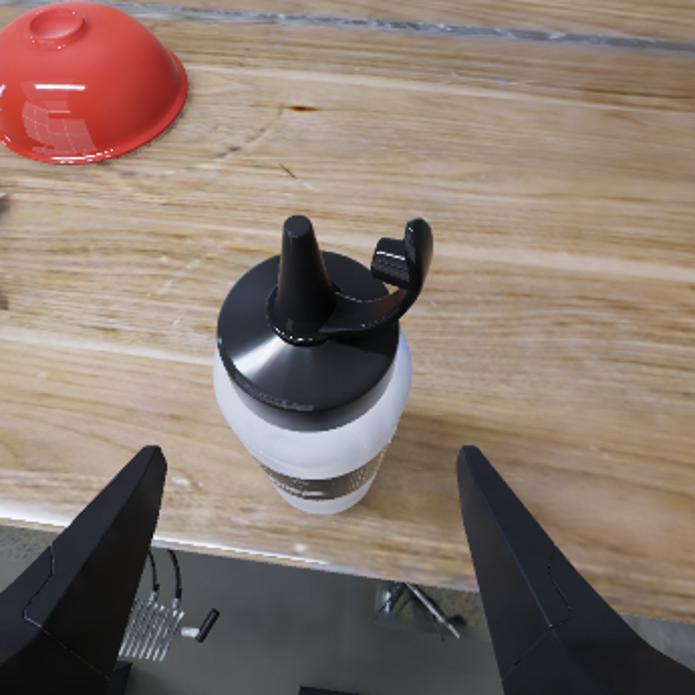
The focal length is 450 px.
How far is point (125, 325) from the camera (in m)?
0.300
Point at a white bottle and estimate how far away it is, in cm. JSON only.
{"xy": [331, 466], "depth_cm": 13.2}
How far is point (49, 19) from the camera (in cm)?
34.5
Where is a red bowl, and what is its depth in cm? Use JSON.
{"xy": [97, 105], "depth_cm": 33.8}
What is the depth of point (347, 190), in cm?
34.9
